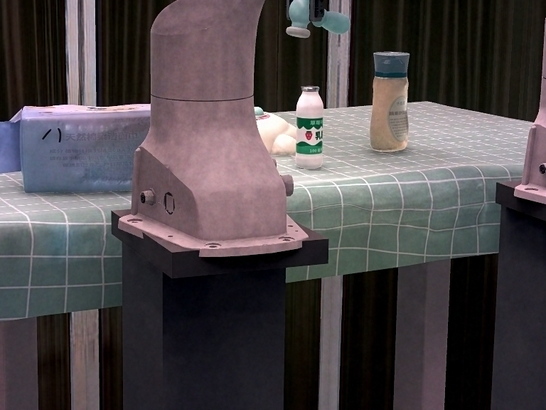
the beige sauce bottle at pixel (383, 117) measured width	0.06 m
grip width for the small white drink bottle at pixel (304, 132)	0.04 m
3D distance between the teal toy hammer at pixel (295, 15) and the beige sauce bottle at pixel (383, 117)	0.21 m
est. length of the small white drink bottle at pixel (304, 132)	0.11 m
